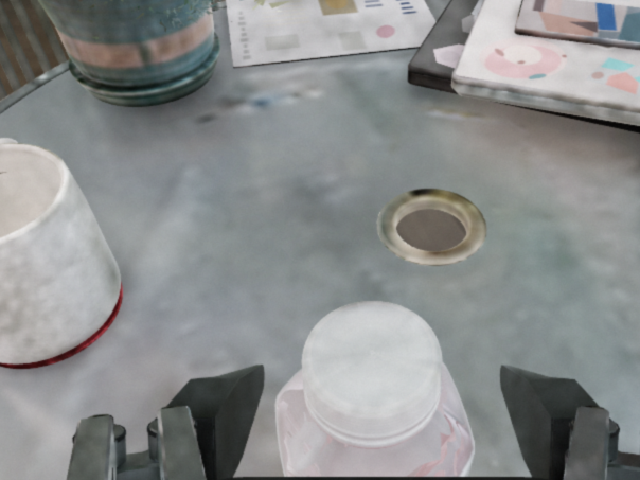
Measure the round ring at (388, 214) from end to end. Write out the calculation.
Real size ≈ 7.7 cm
Endpoints: (376, 227), (487, 227)
Size in the image = 487 − 376 = 111 px
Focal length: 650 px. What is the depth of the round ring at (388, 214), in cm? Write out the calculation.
Distance = focal length × real size / size in the image = 650 × 7.7 / 111 = 45.1 cm
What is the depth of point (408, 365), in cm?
18.9
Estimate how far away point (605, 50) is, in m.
0.53
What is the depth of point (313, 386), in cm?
18.5
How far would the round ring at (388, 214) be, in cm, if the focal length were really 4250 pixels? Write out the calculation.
Distance = focal length × real size / size in the image = 4250 × 7.7 / 111 = 294.8 cm
